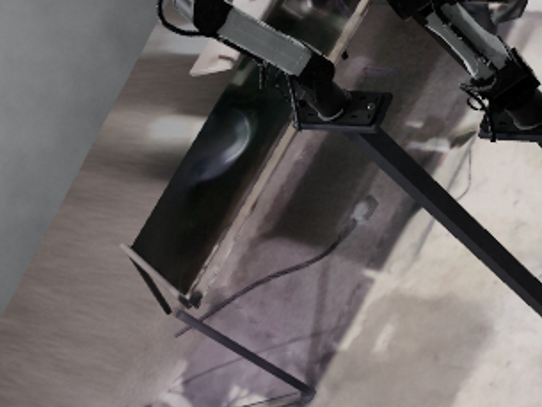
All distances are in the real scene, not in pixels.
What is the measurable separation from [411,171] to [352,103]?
0.765 ft

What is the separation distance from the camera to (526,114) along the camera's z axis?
1992 mm

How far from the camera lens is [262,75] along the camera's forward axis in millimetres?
2235

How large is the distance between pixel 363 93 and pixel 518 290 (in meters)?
0.728

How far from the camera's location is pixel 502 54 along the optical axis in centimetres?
192.2

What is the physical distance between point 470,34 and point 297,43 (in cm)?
44.1

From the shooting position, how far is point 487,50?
190.4cm

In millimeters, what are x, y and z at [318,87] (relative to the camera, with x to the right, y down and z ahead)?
(85, -206, 2264)

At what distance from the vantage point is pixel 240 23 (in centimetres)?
214.9

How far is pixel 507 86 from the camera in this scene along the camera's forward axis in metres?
1.971

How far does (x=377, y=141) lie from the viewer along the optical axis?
240.8 centimetres

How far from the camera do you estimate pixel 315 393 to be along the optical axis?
145.61 inches

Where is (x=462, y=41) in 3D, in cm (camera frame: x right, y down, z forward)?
(28.3, -23.8, 185.8)

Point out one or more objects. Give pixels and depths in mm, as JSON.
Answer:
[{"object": "dark metal tube leg", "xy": [212, 333], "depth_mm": 3468}]
